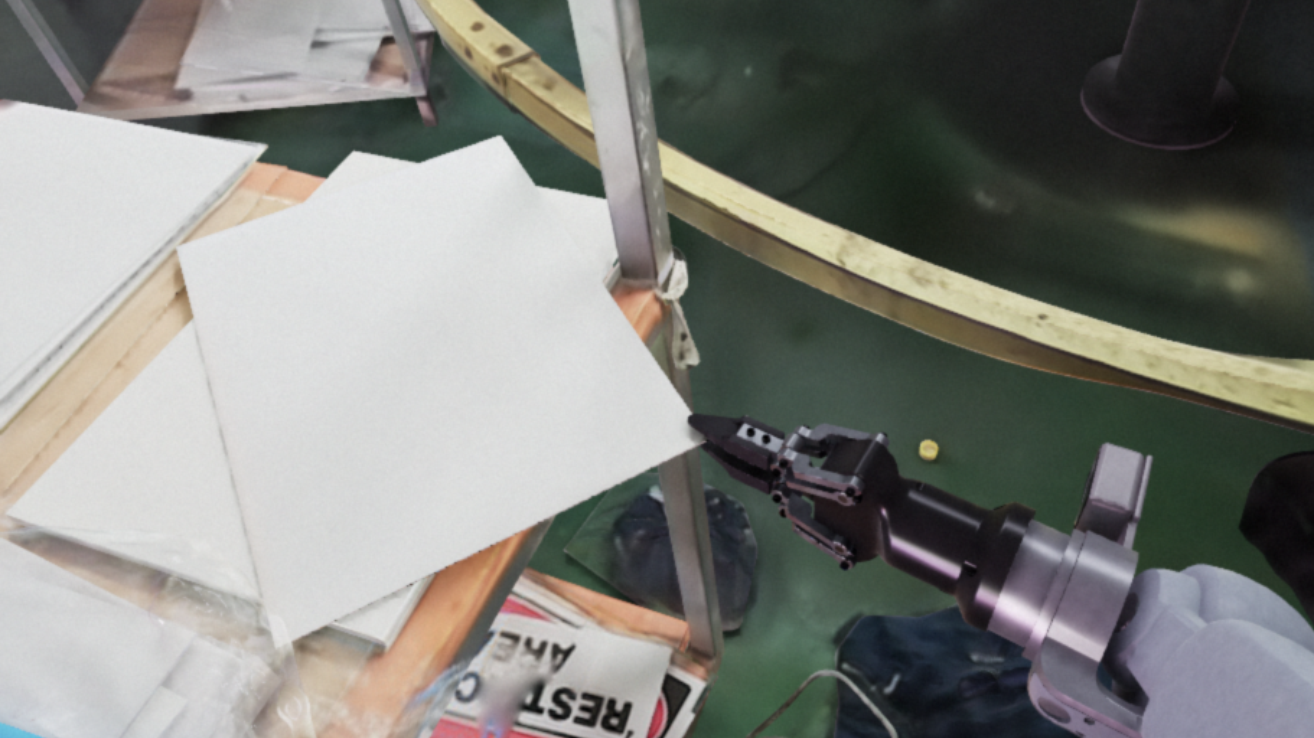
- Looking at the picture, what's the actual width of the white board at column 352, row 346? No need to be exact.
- Approximately 25 centimetres.
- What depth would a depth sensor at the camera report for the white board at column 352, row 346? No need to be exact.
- It's about 62 centimetres away.
